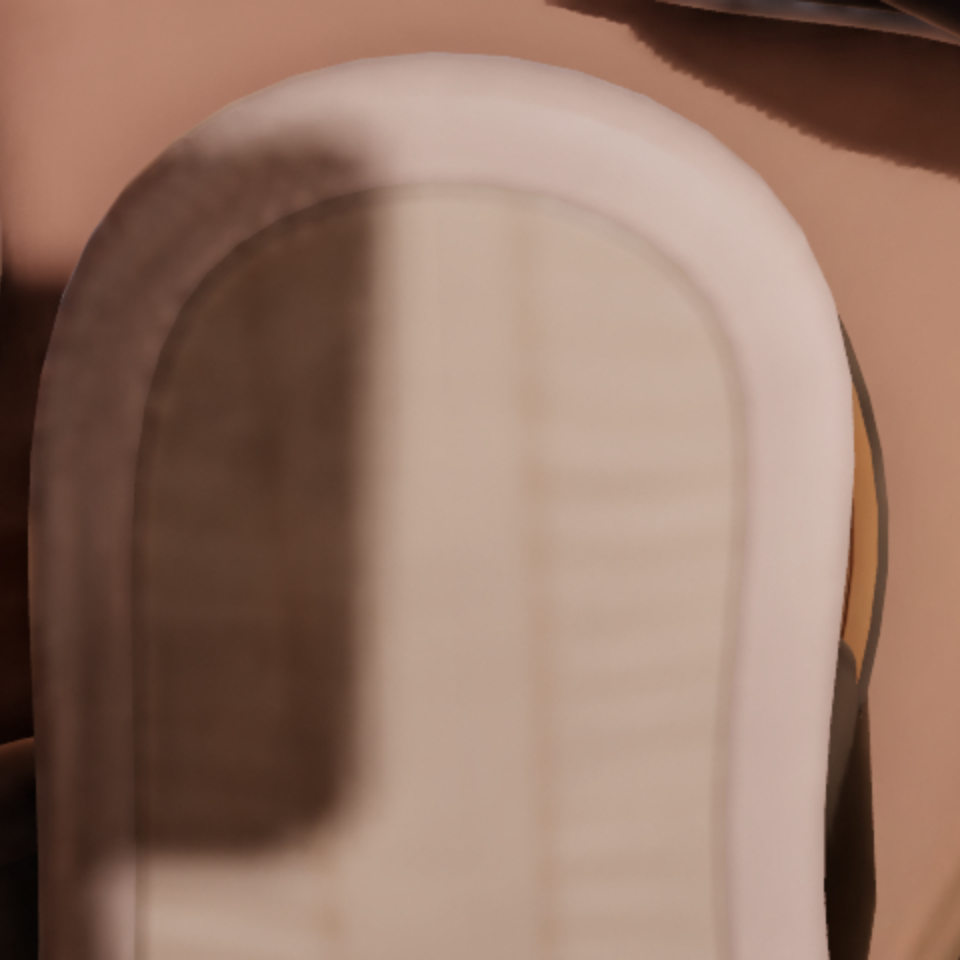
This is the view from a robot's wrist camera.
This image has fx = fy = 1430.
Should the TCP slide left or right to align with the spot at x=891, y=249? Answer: right
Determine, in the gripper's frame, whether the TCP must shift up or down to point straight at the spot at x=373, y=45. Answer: up
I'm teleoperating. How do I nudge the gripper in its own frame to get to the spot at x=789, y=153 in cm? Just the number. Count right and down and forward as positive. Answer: (3.5, -3.0, 5.0)
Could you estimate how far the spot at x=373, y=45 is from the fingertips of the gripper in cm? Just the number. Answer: 6.1
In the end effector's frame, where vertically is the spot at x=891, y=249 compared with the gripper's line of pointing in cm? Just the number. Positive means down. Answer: -2.0
